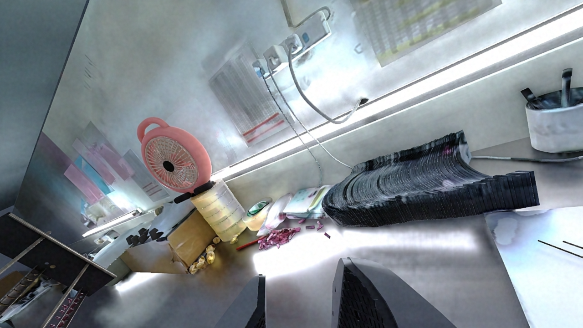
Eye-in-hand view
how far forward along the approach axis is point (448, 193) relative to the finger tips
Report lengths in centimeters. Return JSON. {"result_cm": 19.7}
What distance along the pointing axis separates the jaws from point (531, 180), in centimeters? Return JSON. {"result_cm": 16.8}
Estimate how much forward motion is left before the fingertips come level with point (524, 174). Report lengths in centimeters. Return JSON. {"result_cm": 16.9}
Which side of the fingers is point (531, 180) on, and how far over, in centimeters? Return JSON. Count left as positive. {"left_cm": -31.7}
